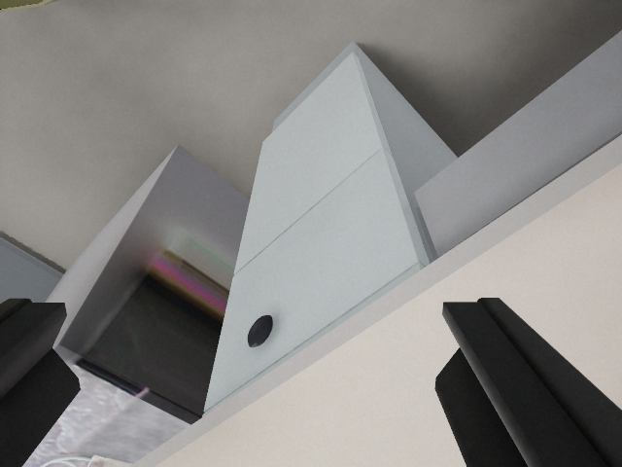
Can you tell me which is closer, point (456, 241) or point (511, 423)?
point (511, 423)

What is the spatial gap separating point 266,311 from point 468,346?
1.107ft

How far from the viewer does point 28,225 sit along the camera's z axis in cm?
112.2

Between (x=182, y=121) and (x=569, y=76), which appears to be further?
(x=182, y=121)

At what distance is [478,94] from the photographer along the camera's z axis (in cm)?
93.8

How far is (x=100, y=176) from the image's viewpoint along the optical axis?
1.05m

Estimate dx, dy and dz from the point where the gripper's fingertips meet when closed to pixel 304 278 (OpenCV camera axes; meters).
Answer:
(0.006, 0.019, 0.278)

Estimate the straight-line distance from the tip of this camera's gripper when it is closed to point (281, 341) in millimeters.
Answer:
252

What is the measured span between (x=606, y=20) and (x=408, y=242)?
33.17 inches

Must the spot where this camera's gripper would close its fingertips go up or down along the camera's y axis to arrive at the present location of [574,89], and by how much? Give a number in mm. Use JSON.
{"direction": "up", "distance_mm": 111}

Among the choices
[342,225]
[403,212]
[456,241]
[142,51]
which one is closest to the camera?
[456,241]

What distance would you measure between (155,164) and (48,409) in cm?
100.4

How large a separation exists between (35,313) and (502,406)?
0.09 m

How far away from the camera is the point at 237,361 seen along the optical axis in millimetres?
390

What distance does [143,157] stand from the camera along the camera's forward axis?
3.340 feet

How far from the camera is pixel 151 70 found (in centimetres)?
91.1

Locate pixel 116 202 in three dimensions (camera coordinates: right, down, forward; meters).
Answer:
(-0.465, -0.073, 1.085)

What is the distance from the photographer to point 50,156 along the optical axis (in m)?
1.02

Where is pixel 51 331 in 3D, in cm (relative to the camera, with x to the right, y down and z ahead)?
(-5.2, 2.0, 9.1)

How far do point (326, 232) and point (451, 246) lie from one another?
150 millimetres

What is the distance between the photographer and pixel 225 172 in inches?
40.93

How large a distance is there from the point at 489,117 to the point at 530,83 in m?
0.10

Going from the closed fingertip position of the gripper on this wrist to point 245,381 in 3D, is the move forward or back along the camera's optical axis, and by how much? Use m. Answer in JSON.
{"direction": "forward", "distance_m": 0.247}

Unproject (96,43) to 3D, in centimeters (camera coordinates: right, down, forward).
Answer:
(-41.6, -36.9, 88.2)

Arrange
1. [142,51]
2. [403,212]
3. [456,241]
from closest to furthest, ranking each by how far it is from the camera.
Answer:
[456,241]
[403,212]
[142,51]

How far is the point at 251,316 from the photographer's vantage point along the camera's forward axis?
0.42 m
